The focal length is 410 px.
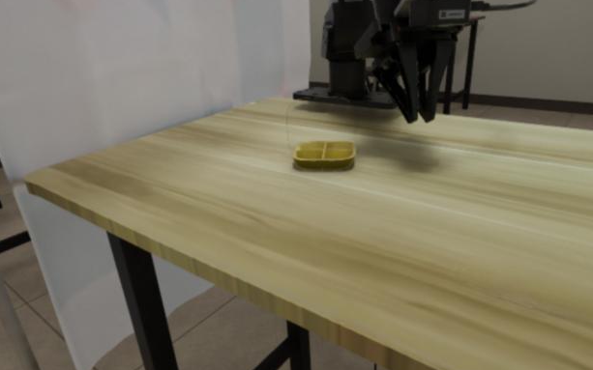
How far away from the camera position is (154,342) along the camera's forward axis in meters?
0.638

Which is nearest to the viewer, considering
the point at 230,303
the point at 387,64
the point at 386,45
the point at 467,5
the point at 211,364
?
the point at 467,5

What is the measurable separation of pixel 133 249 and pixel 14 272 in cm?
143.2

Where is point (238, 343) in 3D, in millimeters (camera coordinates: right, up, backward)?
(-175, -478, -1237)

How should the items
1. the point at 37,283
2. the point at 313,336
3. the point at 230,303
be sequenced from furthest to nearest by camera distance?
the point at 37,283
the point at 230,303
the point at 313,336

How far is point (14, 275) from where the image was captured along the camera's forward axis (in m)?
1.630

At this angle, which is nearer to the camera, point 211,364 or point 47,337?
point 211,364

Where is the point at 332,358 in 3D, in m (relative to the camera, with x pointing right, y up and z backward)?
(0.101, -0.493, -1.164)

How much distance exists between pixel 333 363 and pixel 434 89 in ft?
3.061

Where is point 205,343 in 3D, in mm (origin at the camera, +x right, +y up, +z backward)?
(-276, -481, -1244)

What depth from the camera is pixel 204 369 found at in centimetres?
115.3

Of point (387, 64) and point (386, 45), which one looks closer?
point (386, 45)

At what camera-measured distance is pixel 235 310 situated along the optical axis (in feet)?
4.502

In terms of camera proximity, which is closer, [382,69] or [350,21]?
[382,69]

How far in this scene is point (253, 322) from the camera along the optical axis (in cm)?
131.7

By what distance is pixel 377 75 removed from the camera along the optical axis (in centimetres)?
47.7

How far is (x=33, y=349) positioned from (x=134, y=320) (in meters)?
0.896

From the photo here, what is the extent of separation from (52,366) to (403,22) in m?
1.323

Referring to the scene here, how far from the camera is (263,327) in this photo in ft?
4.235

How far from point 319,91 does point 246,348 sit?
0.824m

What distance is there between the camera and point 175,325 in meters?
1.324

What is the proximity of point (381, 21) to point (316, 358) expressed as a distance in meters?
0.999

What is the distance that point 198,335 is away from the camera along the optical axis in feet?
4.182
